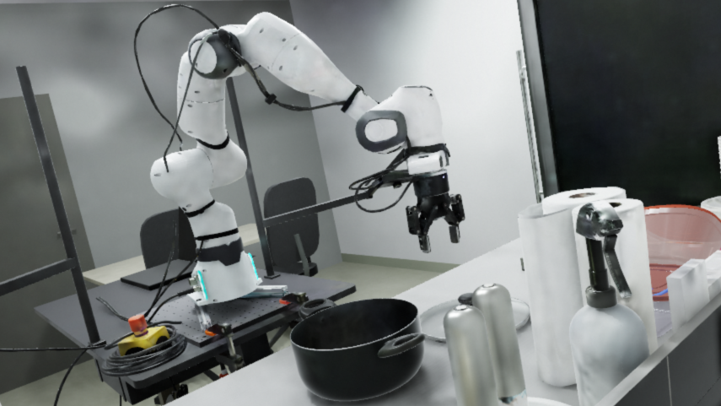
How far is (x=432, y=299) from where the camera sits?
140.9 centimetres

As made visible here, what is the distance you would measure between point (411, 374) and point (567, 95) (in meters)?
1.078

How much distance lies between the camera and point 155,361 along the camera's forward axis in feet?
4.006

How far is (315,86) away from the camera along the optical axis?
121.2cm

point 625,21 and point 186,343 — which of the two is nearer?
point 186,343

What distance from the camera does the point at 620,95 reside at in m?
1.563

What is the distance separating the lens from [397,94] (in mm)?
1145

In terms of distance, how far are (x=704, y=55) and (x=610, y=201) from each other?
31.81 inches

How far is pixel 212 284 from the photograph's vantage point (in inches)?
55.85

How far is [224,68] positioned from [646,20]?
1089mm

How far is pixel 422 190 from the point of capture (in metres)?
1.154

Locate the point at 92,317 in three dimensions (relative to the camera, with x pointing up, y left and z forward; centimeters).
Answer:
(-29.3, 68.4, 143.3)

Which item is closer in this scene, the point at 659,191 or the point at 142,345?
the point at 142,345

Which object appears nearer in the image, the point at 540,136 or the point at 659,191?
the point at 659,191

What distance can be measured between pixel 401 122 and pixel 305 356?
0.489 meters

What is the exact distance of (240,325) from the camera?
4.383 feet

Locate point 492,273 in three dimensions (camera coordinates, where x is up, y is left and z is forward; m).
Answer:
(-0.192, -0.358, 1.516)
